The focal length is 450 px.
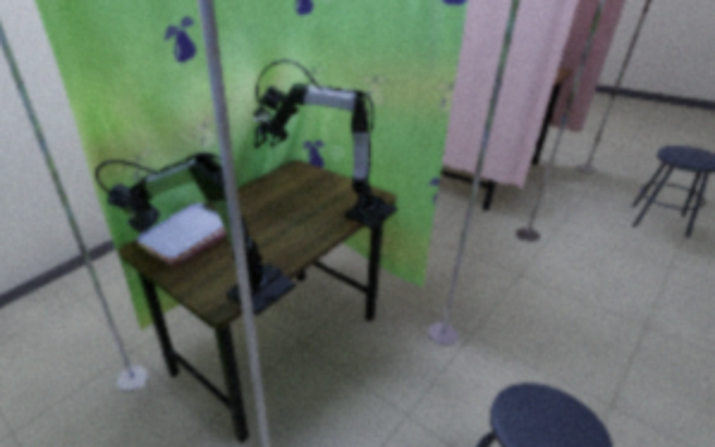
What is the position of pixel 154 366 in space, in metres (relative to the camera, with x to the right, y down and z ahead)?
(-1.027, 0.707, 2.004)

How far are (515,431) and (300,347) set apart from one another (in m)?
1.080

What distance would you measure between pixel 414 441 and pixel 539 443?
0.593 meters

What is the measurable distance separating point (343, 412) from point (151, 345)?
1018 mm

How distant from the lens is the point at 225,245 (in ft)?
5.391

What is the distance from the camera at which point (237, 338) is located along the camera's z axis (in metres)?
2.205

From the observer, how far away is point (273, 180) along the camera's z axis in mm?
2086

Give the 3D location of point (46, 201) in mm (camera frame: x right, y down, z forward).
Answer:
(-1820, -116, 2271)

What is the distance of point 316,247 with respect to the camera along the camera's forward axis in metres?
1.666

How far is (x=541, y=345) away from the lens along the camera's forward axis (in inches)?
92.66

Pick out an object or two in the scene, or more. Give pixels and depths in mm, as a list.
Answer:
- lavender tray (192, 228): 1648 mm

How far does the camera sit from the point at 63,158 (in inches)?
89.72

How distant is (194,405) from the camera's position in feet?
6.110

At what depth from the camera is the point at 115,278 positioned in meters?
2.504

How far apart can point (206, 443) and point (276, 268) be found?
33.38 inches
